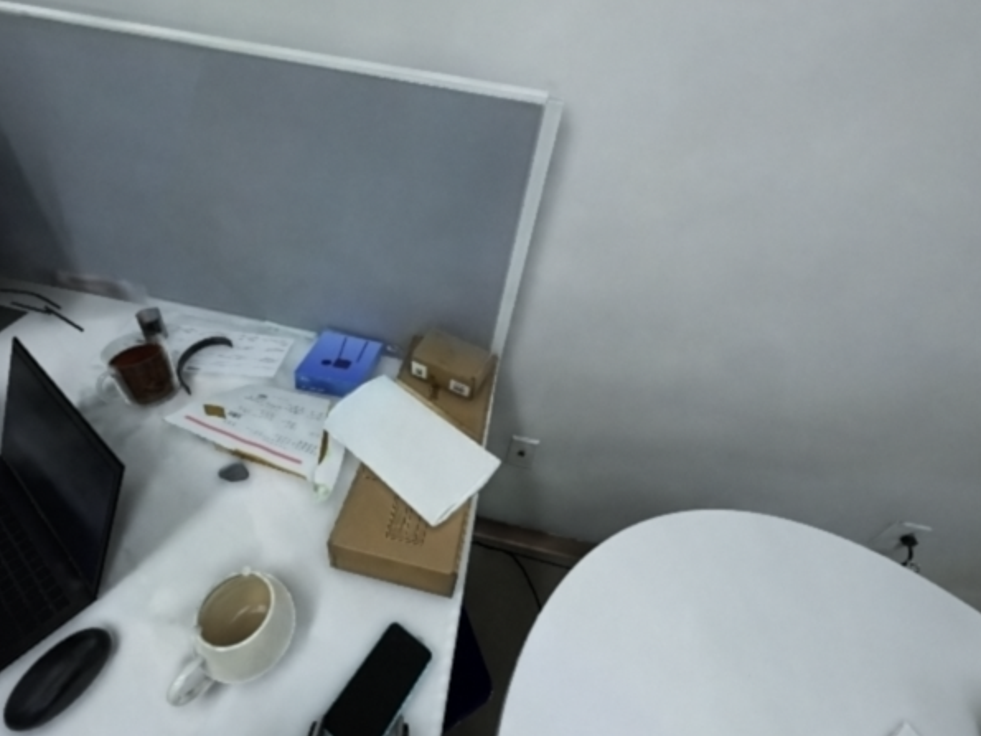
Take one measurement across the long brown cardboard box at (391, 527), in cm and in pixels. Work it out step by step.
Real size ~ 17.9 cm
Endpoints: (339, 512), (462, 547)
Apparent size = sqrt((462 - 339)**2 + (547 - 512)**2) = 128 px
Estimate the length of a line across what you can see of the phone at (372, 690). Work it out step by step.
Real size ~ 7.1 cm
Endpoints: (351, 677), (402, 709)
Apparent size = sqrt((402 - 351)**2 + (709 - 677)**2) = 60 px
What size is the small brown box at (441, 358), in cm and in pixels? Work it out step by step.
Real size ~ 13.6 cm
Endpoints: (417, 347), (484, 378)
Apparent size = sqrt((484 - 417)**2 + (378 - 347)**2) = 74 px
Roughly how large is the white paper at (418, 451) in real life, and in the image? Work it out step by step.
Real size ~ 27.2 cm
Endpoints: (350, 391), (472, 498)
Apparent size = sqrt((472 - 350)**2 + (498 - 391)**2) = 162 px
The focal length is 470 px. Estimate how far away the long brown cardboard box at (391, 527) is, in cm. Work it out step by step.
Depth = focal length * real size / apparent size = 470 * 17.9 / 128 = 65.7 cm
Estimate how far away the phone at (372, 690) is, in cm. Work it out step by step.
Depth = focal length * real size / apparent size = 470 * 7.1 / 60 = 55.6 cm
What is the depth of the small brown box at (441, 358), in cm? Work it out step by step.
Depth = focal length * real size / apparent size = 470 * 13.6 / 74 = 86.4 cm
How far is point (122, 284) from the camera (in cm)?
103.5
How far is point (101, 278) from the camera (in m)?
1.034
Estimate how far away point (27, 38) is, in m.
0.726
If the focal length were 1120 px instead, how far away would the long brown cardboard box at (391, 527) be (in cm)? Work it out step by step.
Depth = focal length * real size / apparent size = 1120 * 17.9 / 128 = 156.6 cm
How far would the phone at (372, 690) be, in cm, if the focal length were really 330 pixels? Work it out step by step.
Depth = focal length * real size / apparent size = 330 * 7.1 / 60 = 39.0 cm
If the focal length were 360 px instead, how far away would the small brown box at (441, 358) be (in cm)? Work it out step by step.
Depth = focal length * real size / apparent size = 360 * 13.6 / 74 = 66.2 cm
